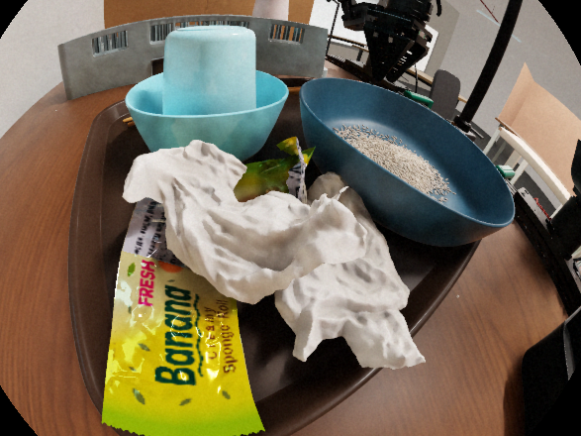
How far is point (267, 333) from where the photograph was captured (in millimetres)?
89

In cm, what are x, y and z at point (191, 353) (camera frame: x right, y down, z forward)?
(-3.4, 4.7, 6.5)

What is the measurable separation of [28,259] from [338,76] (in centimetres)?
55.4

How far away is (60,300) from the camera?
71 millimetres

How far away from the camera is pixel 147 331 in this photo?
0.06 metres

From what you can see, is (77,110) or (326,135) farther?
(77,110)

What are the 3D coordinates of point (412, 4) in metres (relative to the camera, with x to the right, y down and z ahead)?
(0.154, -0.259, 0.164)

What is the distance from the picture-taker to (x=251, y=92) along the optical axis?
135mm

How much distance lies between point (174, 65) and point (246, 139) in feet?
0.21

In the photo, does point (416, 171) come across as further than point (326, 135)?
Yes

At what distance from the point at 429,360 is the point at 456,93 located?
7.348 ft

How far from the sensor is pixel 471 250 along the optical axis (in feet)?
0.41

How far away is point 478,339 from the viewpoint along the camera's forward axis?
0.330 feet

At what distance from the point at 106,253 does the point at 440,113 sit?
7.046ft

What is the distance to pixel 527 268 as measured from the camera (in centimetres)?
15.5

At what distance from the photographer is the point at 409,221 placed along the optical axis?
108mm

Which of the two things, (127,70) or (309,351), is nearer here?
(309,351)
